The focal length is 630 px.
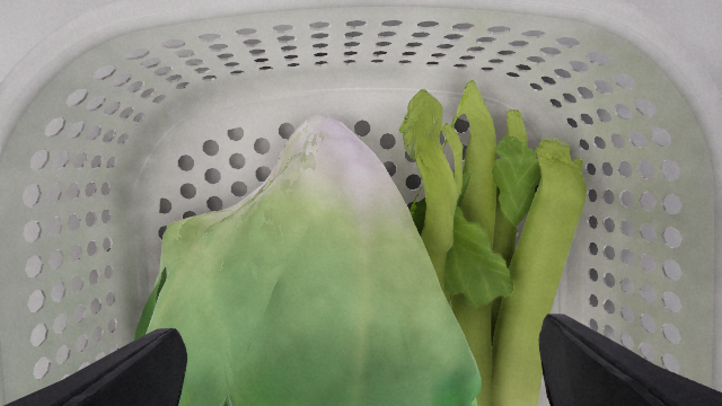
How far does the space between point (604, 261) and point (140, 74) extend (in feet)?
0.64

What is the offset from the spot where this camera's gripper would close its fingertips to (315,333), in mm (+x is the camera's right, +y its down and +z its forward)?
(-14, 16, 58)

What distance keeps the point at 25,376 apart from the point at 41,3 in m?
0.15

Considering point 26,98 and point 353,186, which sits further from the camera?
point 353,186

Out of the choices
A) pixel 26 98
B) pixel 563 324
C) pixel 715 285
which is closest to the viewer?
pixel 563 324

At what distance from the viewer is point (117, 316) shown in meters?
0.27

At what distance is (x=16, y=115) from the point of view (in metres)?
0.18

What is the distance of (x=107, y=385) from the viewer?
109 millimetres

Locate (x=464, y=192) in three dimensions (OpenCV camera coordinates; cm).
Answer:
(4.2, -0.4, 25.8)

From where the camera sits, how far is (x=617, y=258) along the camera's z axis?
255 mm

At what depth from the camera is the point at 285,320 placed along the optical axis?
0.650 ft

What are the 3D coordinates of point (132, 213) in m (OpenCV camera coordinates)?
(-0.097, 0.005, 0.268)

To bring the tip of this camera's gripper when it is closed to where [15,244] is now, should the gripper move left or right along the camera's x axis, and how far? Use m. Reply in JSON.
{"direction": "left", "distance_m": 0.108}

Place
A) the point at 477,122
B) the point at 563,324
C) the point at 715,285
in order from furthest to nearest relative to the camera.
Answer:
1. the point at 477,122
2. the point at 715,285
3. the point at 563,324

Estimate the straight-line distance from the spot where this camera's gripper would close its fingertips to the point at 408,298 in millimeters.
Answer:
78

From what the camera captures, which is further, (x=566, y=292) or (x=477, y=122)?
(x=566, y=292)

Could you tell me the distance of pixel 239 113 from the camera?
0.873 feet

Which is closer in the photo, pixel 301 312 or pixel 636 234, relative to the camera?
pixel 301 312

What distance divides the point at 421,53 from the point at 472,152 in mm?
44

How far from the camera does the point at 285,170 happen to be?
0.776 ft

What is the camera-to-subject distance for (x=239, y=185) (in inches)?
10.83

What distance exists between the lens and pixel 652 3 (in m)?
0.27

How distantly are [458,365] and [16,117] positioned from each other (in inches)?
6.22

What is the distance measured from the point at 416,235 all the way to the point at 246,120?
0.295 ft

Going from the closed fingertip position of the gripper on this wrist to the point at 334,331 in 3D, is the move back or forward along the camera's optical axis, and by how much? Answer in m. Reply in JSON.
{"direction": "forward", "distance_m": 0.059}

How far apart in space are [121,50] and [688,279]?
0.20m

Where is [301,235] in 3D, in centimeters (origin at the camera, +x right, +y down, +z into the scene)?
(-2.0, 1.1, 21.2)
